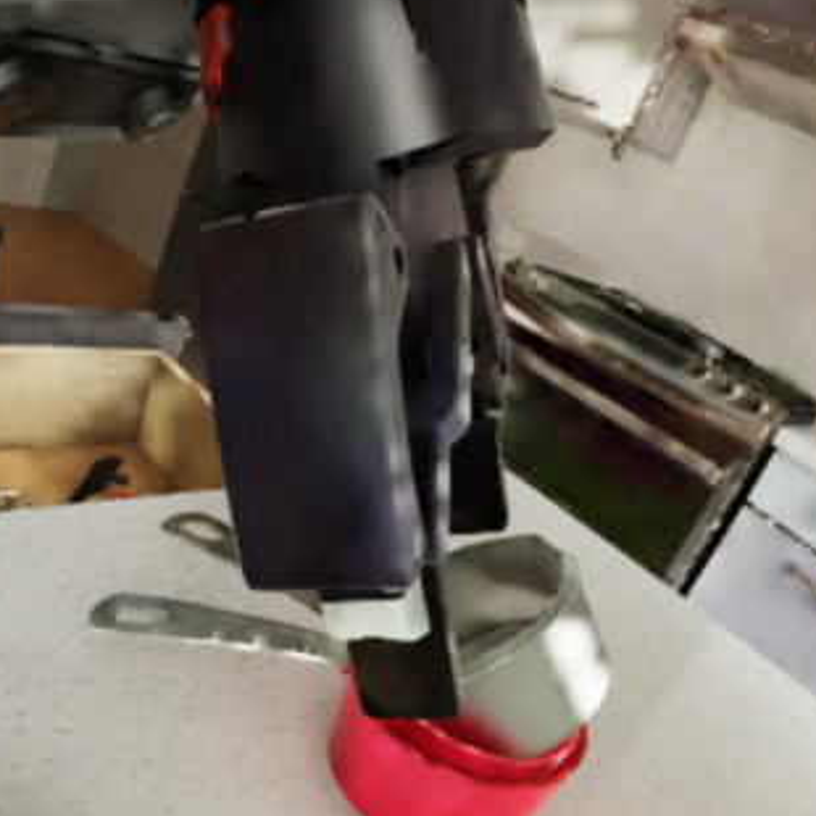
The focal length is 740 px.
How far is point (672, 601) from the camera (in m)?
0.41
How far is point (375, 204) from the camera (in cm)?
9.9
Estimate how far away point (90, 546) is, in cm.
24.3
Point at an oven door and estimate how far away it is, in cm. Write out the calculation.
Location: (548, 414)
Opposite edges: (565, 502), (630, 389)
Size in the image = √((630 - 565)² + (502 - 389)²) = 130 px
Real size ≈ 28.8 cm
Distance = focal length · real size / size in the image = 740 · 28.8 / 130 = 163.9 cm
